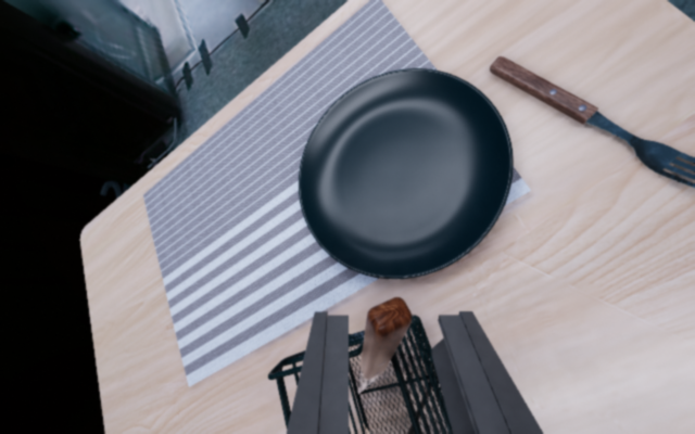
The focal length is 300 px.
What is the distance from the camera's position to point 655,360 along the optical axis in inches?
8.59

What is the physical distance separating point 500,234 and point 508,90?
140 mm

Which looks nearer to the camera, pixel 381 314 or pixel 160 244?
pixel 381 314

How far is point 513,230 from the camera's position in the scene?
0.269 metres

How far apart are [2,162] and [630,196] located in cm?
190.0

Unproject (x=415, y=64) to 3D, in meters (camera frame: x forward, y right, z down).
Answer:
(0.332, 0.075, -0.168)

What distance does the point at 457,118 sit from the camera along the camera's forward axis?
29.1cm

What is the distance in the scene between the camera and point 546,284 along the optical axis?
0.826 feet

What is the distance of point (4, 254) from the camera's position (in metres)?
1.084

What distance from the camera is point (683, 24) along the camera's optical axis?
0.803 feet

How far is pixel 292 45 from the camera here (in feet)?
4.351

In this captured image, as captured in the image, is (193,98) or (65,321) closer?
(65,321)

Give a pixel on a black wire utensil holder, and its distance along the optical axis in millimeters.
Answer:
[433, 383], 216 millimeters

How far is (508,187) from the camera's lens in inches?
9.87

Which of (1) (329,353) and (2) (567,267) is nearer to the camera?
(1) (329,353)

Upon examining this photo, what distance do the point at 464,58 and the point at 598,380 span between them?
309 mm

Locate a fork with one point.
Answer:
[573,105]

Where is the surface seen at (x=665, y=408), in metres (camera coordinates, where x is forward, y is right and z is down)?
(0.212, 0.223, 0.135)

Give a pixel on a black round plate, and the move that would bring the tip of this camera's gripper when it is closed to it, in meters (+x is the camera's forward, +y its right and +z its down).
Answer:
[436,192], offset (0.178, 0.069, -0.068)

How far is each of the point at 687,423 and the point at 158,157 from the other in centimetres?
179.1
